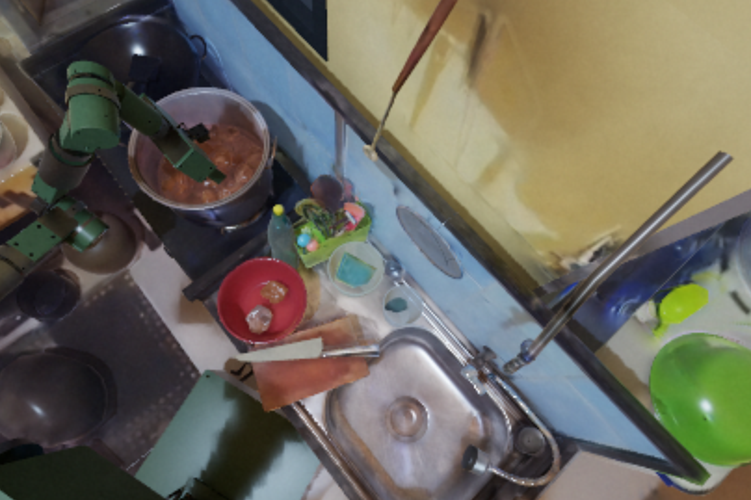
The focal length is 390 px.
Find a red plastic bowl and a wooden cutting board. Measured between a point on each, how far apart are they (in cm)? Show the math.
Red plastic bowl: at (248, 277), depth ~ 93.1 cm
Wooden cutting board: at (285, 381), depth ~ 84.1 cm
Gap across the image ~ 24.7 cm
Depth gap = 93.1 - 84.1 = 9.0 cm
Total distance = sqrt(gap across the image**2 + depth gap**2) = sqrt(24.7**2 + 9.0**2) = 26.3 cm
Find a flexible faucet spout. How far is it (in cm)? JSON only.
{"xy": [474, 454], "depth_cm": 77.5}
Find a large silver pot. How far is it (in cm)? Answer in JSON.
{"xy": [233, 207], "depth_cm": 86.1}
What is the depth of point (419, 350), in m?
1.03
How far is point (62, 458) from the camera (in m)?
0.56
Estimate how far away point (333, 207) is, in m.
0.85
